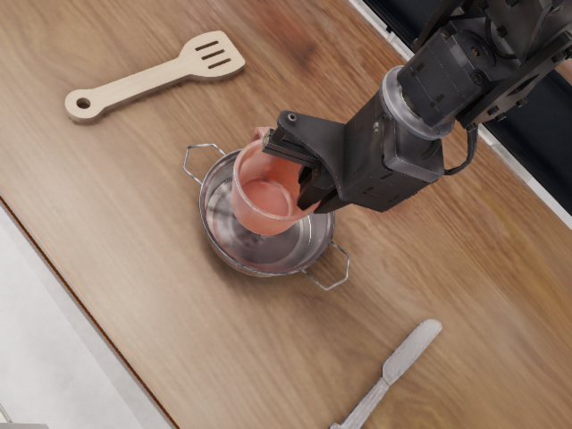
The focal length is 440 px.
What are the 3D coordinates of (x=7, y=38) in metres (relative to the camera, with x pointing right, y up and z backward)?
(-0.211, 0.133, -0.335)

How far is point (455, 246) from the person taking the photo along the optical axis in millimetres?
388

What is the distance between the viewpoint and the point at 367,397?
0.303 metres

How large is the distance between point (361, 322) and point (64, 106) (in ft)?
0.893

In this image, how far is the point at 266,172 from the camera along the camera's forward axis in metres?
0.313

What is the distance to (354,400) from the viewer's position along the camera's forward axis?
30.3 cm

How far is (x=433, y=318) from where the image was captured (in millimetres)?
351

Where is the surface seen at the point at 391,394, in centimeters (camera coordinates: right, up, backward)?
(7.5, -12.8, -31.4)

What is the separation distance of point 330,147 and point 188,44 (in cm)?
21.1

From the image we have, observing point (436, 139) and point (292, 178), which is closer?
point (436, 139)

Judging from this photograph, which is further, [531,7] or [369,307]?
[369,307]

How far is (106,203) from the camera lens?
30.6 centimetres

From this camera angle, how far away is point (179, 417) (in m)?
0.266

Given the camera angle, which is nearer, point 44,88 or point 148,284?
point 148,284

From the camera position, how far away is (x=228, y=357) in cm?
28.9

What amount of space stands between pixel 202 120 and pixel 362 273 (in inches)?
7.03

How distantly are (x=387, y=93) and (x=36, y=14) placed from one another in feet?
1.014
